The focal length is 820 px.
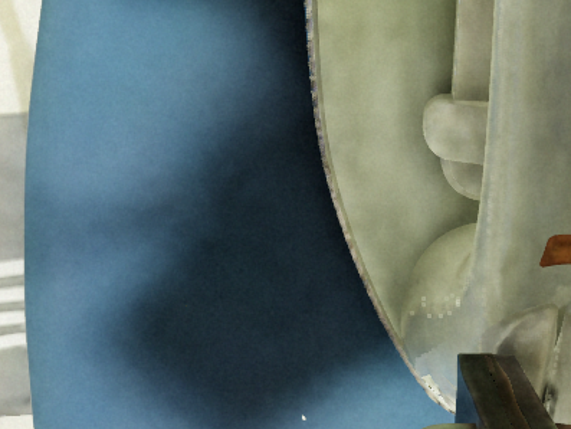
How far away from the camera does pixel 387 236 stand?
0.818 feet

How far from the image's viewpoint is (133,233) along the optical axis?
297mm

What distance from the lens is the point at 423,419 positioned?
12.40 inches

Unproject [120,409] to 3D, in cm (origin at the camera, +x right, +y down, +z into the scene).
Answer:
(-6.4, 7.5, 32.4)

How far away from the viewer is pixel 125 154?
0.29m

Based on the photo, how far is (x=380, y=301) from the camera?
10.47 inches

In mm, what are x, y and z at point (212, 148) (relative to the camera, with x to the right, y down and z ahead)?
(-25, -22, 282)

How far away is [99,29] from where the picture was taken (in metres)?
0.27

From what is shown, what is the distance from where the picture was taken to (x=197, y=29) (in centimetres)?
26.8

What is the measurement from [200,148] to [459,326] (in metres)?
0.13

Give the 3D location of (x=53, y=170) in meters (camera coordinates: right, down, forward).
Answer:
(-0.080, -0.015, 0.293)

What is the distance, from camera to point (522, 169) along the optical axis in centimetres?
14.8

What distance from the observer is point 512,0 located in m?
0.14
